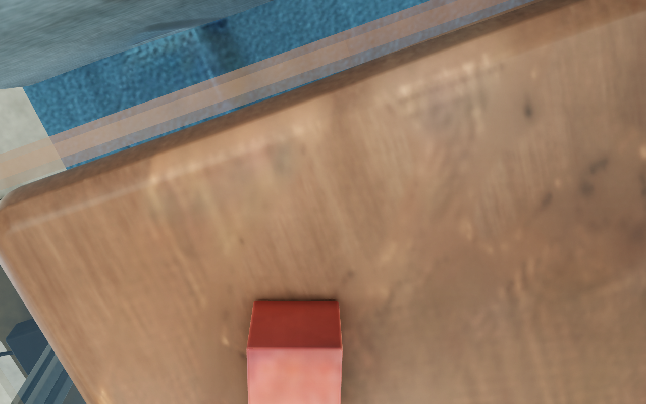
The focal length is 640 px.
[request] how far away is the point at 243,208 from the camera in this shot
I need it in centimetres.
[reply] It's 20.5 centimetres away.
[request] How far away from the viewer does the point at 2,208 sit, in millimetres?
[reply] The camera is 208 millimetres from the point at 2,208.
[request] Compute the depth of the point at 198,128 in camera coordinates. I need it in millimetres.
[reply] Estimated at 206 millimetres.
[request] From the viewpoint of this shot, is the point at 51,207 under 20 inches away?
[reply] Yes
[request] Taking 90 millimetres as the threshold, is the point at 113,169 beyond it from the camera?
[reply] Yes
